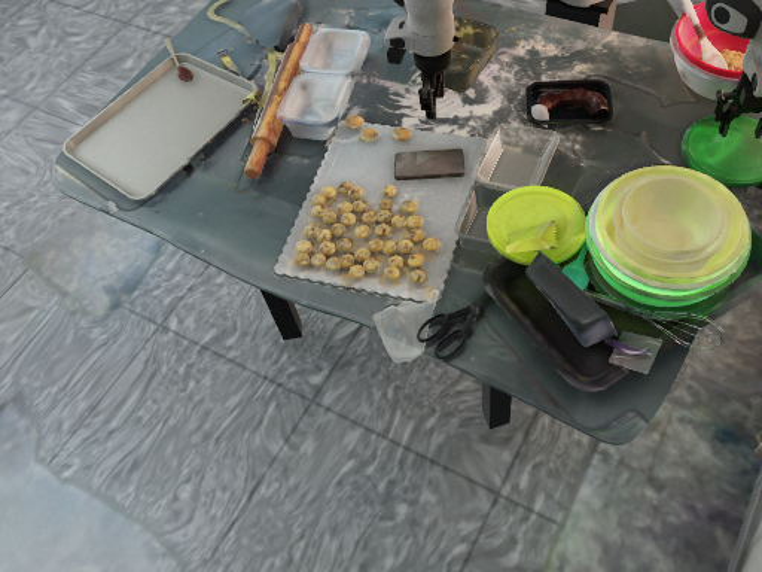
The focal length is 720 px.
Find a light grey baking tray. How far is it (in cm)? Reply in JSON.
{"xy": [174, 115], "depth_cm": 174.9}
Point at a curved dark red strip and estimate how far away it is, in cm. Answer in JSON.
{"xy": [591, 105], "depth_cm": 157.9}
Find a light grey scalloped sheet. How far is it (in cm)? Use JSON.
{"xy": [433, 204], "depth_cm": 149.6}
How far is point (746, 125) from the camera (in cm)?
150.7
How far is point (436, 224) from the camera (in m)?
1.467
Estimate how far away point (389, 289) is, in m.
1.392
